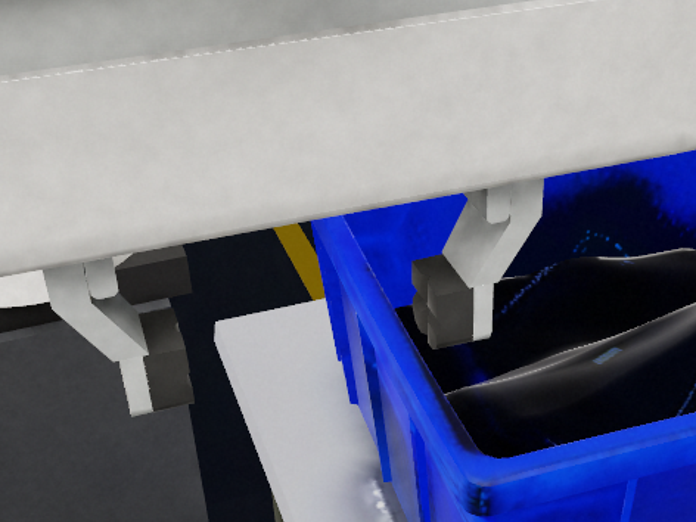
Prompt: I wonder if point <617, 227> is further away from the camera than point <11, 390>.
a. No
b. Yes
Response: b

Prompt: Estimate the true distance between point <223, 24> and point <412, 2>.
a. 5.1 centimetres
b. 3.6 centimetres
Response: b

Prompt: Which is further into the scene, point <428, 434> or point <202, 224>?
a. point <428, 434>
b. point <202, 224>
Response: a

